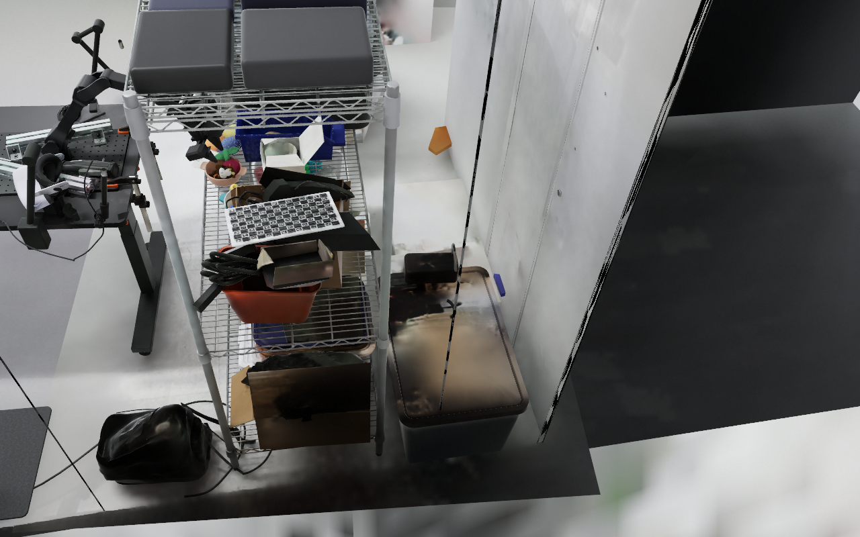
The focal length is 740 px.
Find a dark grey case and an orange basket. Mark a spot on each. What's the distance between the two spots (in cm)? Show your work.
Dark grey case: at (295, 47), depth ≈ 148.0 cm
Orange basket: at (256, 278), depth ≈ 202.0 cm
Difference across the image ≈ 51.0 cm
Depth difference = 202.0 − 148.0 = 54.0 cm
Straight-line distance = √(difference across the image² + depth difference²) = √(51.0² + 54.0²) = 74.3 cm
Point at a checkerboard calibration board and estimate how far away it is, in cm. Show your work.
Position in the image: (307, 213)
Opposite edges: (227, 228), (336, 208)
Size in the image = √((336 − 227)² + (228 − 208)²) = 111 px
Physical size ≈ 29.6 cm
Distance = focal length × physical size / size in the image = 740 × 29.6 / 111 = 197.3 cm
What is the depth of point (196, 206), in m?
3.45
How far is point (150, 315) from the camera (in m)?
2.92
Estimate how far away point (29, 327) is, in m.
2.96
